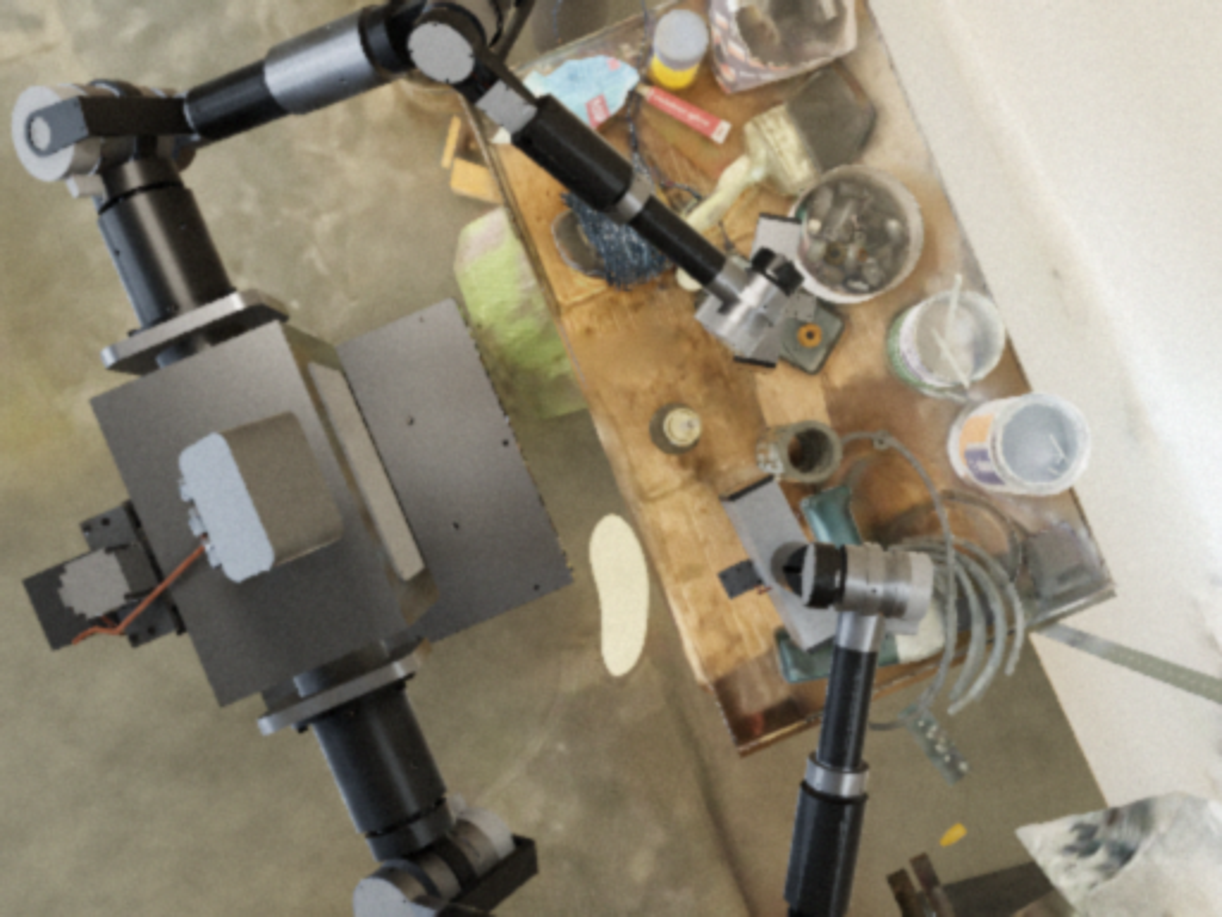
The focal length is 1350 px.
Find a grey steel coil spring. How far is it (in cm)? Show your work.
Position in the image: (826, 452)
Endpoints: (798, 423), (798, 481)
Span in the image = 481 - 423 = 58 px
Physical span ~ 5.9 cm
Depth = focal length * physical span / span in the image = 1350 * 5.9 / 58 = 137.3 cm
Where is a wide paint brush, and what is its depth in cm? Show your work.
Position in the image: (826, 122)
Endpoints: (745, 124), (794, 190)
Span in the image = sqrt((794 - 745)**2 + (190 - 124)**2) = 82 px
Physical span ~ 9.5 cm
Depth = focal length * physical span / span in the image = 1350 * 9.5 / 82 = 156.4 cm
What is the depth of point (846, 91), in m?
1.558
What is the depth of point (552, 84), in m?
1.524
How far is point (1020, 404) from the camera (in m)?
1.455
